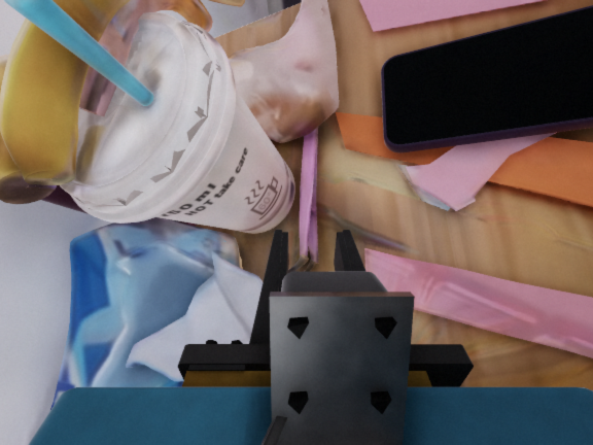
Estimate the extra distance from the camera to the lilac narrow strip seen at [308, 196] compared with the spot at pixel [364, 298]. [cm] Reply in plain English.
Along the optical axis, the lilac narrow strip seen at [308, 196] is offset behind the spot at pixel [364, 298] by 13.0 centimeters.
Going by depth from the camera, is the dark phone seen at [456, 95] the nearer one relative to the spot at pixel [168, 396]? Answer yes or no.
No.
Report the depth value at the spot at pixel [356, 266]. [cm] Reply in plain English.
Along the camera's viewing axis, the spot at pixel [356, 266] is 12.3 centimeters out.
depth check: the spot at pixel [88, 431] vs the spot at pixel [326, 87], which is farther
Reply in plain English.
Of the spot at pixel [88, 431] and the spot at pixel [326, 87], the one sitting further away is the spot at pixel [326, 87].
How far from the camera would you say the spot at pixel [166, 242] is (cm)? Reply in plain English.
The distance between the camera and the spot at pixel [166, 242] comes out to 17.6 centimeters.
